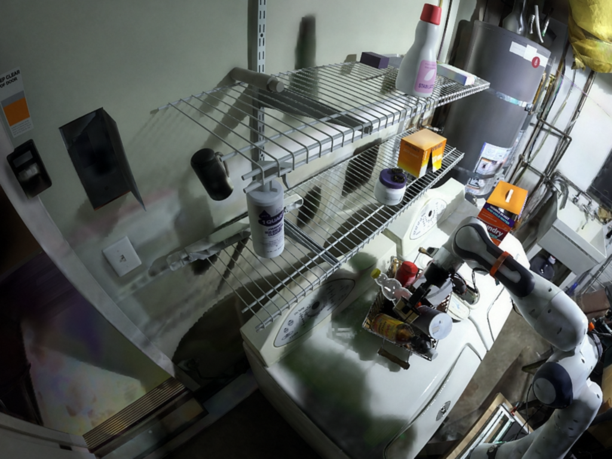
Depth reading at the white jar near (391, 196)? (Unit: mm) around 851 millimeters
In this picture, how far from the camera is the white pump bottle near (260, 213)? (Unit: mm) around 587 millimeters
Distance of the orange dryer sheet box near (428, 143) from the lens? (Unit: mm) around 941 millimeters
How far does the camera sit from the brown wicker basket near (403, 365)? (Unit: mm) around 706 millimeters
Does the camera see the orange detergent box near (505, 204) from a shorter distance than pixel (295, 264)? yes
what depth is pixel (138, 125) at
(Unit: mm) around 457 millimeters
